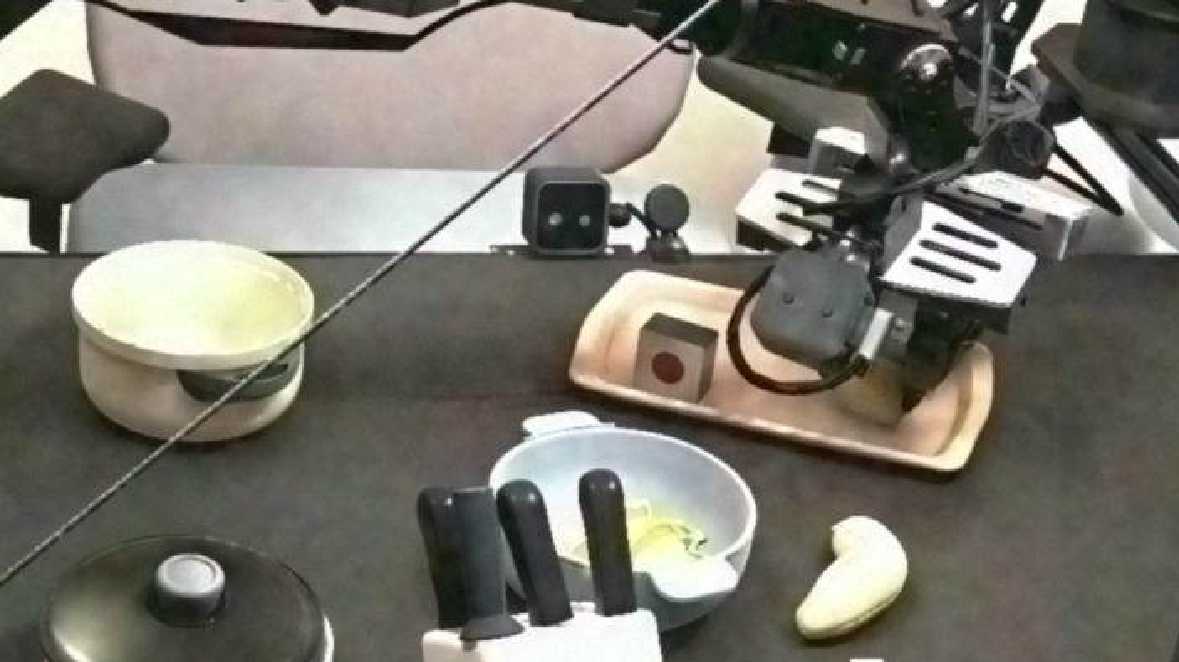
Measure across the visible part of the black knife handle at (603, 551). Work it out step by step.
Physical span ≈ 5.4 cm
Opposite edges: (603, 469), (603, 616)
Span in pixels = 616 - 469 = 147 px
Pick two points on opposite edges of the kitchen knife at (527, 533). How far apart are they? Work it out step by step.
Physical span ≈ 5.4 cm
Opposite edges: (514, 481), (550, 625)
Span in pixels = √((550 - 514)² + (625 - 481)²) = 148 px
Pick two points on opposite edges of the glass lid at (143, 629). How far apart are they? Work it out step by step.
Physical span ≈ 11.6 cm
Opposite edges: (38, 629), (327, 629)
Span in pixels = 327 - 38 = 289 px
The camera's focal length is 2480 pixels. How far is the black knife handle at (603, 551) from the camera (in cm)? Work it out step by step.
Depth = focal length · physical span / span in pixels = 2480 · 5.4 / 147 = 91.1 cm
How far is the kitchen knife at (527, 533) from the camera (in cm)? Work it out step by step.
Depth = focal length · physical span / span in pixels = 2480 · 5.4 / 148 = 90.5 cm
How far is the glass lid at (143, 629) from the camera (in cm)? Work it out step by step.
Depth = focal length · physical span / span in pixels = 2480 · 11.6 / 289 = 99.5 cm
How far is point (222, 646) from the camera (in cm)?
100.6
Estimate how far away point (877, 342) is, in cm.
115.7
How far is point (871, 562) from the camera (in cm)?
115.3
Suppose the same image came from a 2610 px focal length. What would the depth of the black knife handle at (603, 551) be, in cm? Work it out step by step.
Depth = focal length · physical span / span in pixels = 2610 · 5.4 / 147 = 95.9 cm
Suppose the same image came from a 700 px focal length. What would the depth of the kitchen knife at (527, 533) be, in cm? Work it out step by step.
Depth = focal length · physical span / span in pixels = 700 · 5.4 / 148 = 25.5 cm
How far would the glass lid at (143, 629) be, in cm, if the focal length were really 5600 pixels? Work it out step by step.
Depth = focal length · physical span / span in pixels = 5600 · 11.6 / 289 = 224.8 cm
